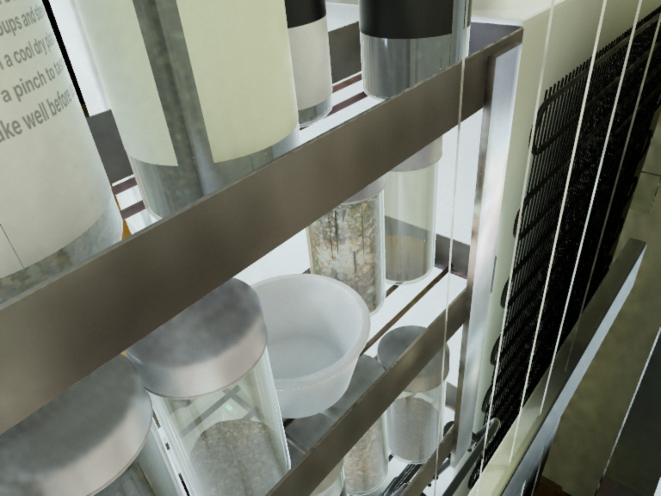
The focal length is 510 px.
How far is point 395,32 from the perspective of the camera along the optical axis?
19.3cm

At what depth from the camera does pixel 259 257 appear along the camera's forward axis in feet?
0.467

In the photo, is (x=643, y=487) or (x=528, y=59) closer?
(x=528, y=59)

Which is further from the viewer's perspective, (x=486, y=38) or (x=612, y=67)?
(x=612, y=67)

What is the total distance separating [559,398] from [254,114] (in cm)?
62.8

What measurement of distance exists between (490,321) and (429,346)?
0.314m

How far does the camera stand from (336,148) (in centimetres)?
15.3

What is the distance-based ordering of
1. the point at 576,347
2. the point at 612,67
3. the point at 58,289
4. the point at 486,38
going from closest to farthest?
the point at 58,289 < the point at 486,38 < the point at 612,67 < the point at 576,347

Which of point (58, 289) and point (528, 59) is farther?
point (528, 59)

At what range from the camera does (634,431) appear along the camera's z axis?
74.47 inches

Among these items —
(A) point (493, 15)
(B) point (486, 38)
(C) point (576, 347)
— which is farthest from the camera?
(C) point (576, 347)

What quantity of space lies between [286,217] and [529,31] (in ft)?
1.002

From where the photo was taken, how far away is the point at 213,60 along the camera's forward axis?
116 mm

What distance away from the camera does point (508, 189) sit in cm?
44.7

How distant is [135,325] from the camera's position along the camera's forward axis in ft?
0.385

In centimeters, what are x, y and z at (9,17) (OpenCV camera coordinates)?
(-6.2, -4.4, 9.8)

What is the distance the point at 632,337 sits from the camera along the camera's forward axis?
4.215 ft

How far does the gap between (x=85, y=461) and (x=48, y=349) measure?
0.038m

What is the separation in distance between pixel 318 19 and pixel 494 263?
0.178 metres

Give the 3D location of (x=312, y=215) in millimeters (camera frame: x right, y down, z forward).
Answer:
(-5, -10, 155)

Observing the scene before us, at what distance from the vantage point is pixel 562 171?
1.838 feet

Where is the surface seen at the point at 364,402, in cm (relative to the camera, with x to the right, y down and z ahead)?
(1.5, 6.8, 22.6)

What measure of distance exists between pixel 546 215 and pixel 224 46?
0.525 m
